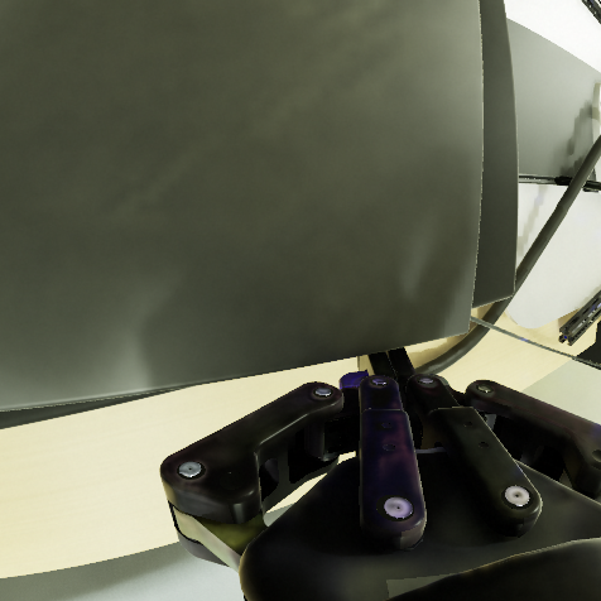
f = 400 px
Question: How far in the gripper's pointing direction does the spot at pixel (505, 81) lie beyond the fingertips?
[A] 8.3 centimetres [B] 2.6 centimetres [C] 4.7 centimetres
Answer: [C]

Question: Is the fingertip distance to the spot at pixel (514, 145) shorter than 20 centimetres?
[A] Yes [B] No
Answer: [A]

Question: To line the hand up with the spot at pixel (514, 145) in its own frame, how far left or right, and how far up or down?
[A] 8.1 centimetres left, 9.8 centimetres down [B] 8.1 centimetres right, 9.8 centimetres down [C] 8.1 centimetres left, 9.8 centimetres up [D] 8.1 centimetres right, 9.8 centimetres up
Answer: [D]

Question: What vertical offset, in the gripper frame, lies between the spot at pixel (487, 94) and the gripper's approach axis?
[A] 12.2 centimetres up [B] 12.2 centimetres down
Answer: [A]

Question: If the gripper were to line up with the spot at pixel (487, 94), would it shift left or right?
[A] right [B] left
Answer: [A]

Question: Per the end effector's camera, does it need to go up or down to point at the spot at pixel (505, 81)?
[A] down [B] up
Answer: [B]

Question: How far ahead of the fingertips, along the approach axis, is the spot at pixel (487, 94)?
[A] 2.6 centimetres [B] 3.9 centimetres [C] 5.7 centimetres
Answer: [B]

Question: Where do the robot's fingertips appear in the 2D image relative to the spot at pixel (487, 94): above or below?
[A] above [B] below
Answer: [B]

